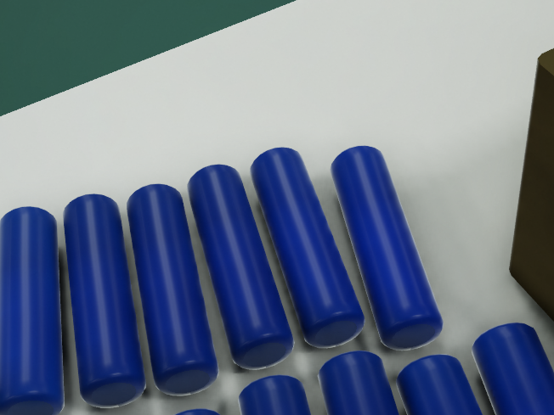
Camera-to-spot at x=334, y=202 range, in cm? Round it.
In camera coordinates, the spot at x=334, y=202 has a depth of 29 cm.
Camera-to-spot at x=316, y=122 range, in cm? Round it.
In camera coordinates, the spot at x=316, y=122 has a depth of 32 cm.
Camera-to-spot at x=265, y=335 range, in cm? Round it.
In camera coordinates, the spot at x=265, y=335 has a depth of 24 cm.
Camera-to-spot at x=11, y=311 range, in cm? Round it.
In camera coordinates, the spot at x=11, y=311 has a depth of 25 cm.
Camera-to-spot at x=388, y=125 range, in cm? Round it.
In camera coordinates, the spot at x=388, y=125 has a depth of 31 cm.
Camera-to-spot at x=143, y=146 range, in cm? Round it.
In camera coordinates, the spot at x=143, y=146 has a depth of 31 cm.
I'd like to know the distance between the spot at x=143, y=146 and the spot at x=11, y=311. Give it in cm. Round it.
In the real scene, the spot at x=143, y=146 and the spot at x=11, y=311 are separated by 9 cm, point to point.
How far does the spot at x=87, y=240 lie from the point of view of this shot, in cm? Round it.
The camera sees the spot at x=87, y=240 at a depth of 26 cm.
